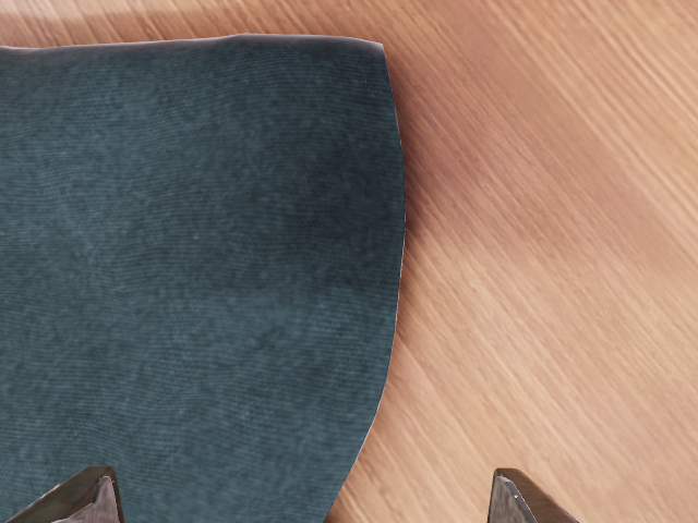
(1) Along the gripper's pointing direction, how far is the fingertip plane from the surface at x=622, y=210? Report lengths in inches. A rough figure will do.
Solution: 3 in.
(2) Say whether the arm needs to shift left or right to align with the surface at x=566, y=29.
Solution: Right.
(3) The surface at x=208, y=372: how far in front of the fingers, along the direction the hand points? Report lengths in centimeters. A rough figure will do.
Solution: 5 cm.
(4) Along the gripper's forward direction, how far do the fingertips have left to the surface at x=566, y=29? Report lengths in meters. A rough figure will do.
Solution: 0.10 m.
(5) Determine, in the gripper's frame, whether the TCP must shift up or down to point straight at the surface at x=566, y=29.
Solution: Up.
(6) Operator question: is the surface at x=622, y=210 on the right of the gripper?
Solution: Yep.
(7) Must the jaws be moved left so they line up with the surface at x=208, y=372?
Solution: Yep.
